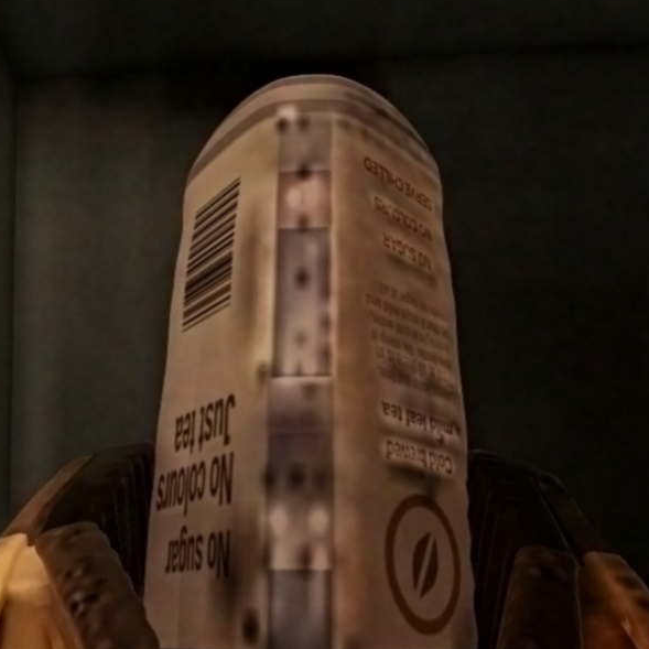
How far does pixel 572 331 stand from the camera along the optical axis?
8.43 inches

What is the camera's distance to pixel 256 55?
252 mm

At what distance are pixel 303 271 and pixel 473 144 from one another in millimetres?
160

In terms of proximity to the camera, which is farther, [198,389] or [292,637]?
[198,389]

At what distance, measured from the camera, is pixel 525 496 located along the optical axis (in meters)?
0.103

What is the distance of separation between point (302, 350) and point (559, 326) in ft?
0.444

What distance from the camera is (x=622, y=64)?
0.284 m

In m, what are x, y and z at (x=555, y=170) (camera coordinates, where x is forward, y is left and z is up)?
(0.249, -0.094, 0.063)

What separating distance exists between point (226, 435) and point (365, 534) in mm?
31

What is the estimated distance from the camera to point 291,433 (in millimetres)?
104

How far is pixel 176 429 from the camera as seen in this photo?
0.123 meters

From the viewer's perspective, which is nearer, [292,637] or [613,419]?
[292,637]

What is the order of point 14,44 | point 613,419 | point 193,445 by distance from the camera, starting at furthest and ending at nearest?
1. point 14,44
2. point 613,419
3. point 193,445

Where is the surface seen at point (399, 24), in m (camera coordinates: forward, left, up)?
(0.254, -0.031, 0.124)

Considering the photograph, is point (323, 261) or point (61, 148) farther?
point (61, 148)

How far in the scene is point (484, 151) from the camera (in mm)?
249

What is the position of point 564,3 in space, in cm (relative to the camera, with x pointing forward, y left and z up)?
(26.3, -10.2, 13.6)

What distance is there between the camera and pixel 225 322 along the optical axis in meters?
0.122

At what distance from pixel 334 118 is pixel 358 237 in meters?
0.031

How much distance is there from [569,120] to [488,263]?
0.088 meters

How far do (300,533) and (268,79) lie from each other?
211 mm

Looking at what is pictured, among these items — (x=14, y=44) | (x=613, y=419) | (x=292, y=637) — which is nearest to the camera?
(x=292, y=637)

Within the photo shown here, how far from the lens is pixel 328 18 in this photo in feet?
0.802
